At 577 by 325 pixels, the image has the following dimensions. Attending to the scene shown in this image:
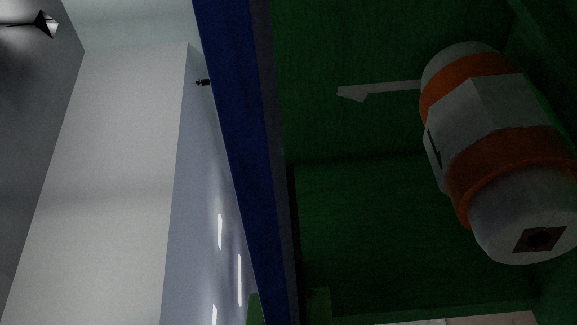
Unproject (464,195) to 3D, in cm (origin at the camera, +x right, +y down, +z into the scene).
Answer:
(8.7, 1.6, 24.3)

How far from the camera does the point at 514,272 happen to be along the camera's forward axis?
31.8cm

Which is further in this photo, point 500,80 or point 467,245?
point 467,245

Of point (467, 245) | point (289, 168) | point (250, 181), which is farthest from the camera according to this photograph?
point (289, 168)

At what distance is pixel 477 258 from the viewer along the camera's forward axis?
32.7 cm

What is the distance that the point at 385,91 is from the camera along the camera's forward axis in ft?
1.12

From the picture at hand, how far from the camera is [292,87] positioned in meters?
0.34

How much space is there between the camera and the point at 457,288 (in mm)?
313

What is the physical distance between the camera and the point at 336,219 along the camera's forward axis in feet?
1.16

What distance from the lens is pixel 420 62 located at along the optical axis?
326 millimetres

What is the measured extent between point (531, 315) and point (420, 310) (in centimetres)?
9.9

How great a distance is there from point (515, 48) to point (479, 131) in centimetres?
9.7

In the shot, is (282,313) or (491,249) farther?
(491,249)

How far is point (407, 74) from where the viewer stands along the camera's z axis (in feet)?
1.09

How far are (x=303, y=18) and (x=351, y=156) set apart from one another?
0.13 metres

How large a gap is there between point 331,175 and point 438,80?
0.13 meters

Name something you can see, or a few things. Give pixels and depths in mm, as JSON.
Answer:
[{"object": "white cylinder", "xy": [510, 193], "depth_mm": 225}, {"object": "blue board", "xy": [258, 198], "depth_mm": 76}, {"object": "orange band", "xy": [495, 156], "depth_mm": 234}]

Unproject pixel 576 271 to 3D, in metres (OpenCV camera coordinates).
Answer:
(0.155, 0.058, 0.263)
